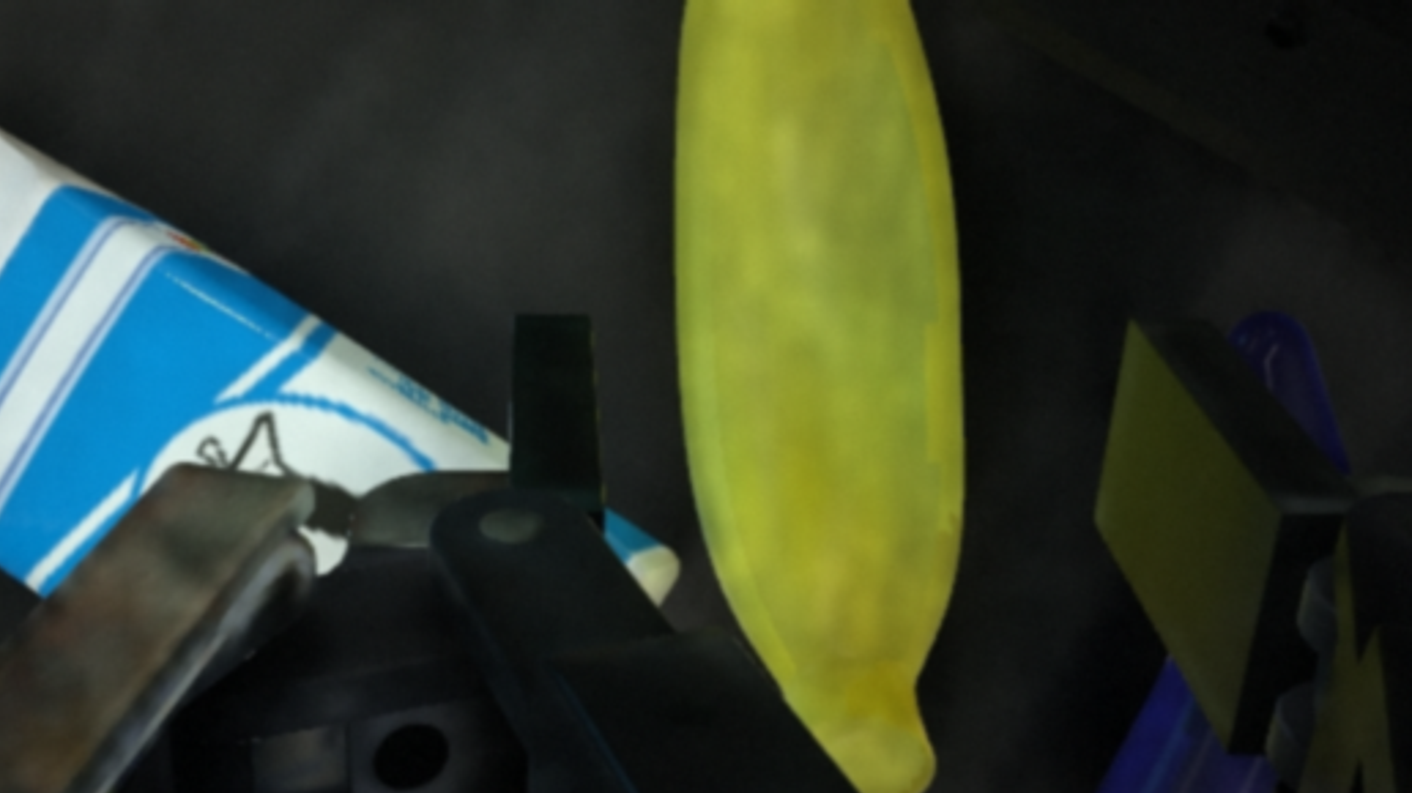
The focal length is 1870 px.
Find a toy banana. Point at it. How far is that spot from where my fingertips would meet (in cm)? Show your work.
Where the fingertips would meet: pixel (846, 399), depth ≈ 17.4 cm
Toy banana: pixel (816, 512), depth ≈ 19.5 cm
Forward = object depth - fingertip depth = 19.5 - 17.4 = 2.1 cm
Right of the fingertips ≈ 0.0 cm
Down from the fingertips ≈ 1.1 cm
Straight-line distance = √(forward² + right² + down²) = √(2.1² + 0.0² + 1.1²) = 2.4 cm
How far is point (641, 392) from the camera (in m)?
0.231
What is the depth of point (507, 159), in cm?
23.4
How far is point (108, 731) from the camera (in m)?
0.098
